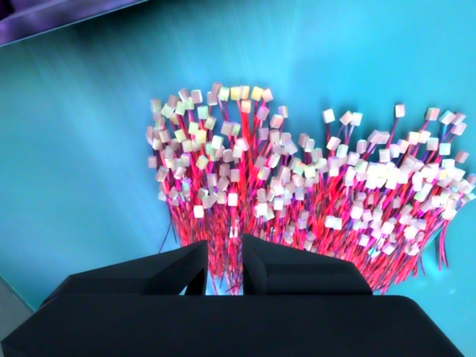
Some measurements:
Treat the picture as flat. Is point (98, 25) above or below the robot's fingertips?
above
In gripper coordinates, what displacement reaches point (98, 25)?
2.1 inches to the left, 3.9 inches up and 0.7 inches forward
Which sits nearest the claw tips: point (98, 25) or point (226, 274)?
point (226, 274)
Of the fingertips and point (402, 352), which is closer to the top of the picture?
the fingertips
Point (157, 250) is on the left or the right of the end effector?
left
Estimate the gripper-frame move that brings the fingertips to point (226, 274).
0.1 inches to the left, 2.0 inches down and 2.1 inches forward
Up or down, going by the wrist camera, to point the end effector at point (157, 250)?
down
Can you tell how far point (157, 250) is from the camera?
~7.4 inches
